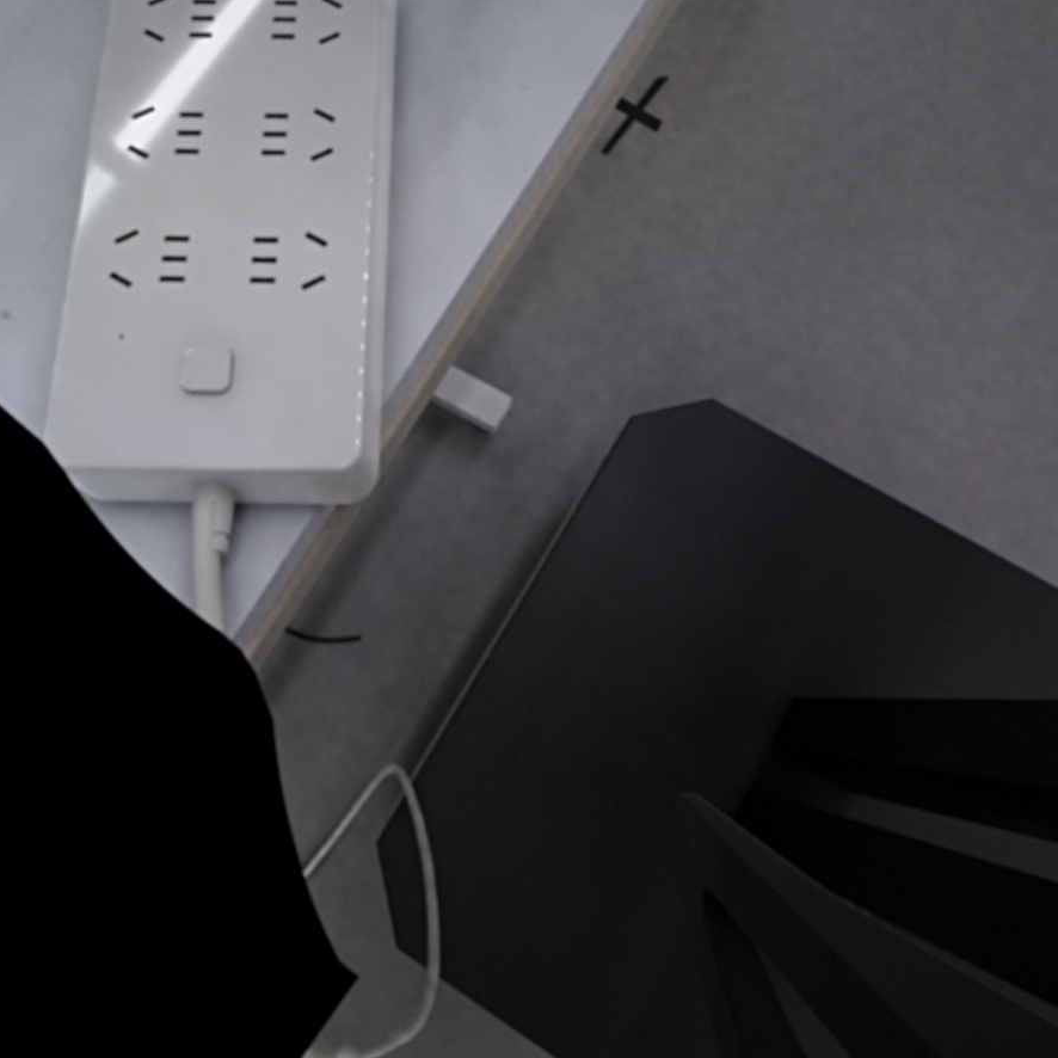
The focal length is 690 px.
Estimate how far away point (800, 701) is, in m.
0.63
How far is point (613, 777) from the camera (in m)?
0.63
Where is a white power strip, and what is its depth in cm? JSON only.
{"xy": [253, 143], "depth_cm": 20.2}
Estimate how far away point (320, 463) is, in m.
0.18
